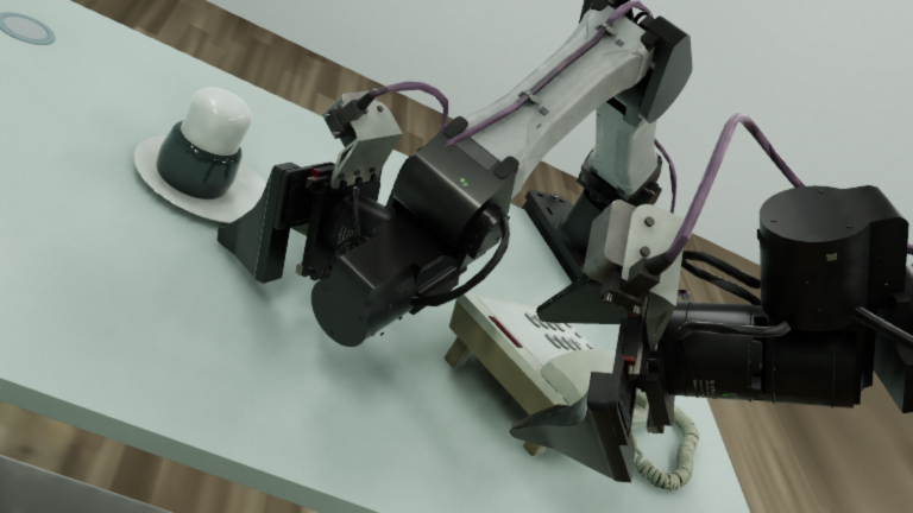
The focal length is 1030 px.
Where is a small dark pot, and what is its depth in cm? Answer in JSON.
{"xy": [212, 177], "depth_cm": 92.4}
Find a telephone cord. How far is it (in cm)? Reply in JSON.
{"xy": [654, 474], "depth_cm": 93.9}
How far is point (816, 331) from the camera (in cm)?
57.6
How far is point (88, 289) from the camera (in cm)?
77.2
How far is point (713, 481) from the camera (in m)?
0.994
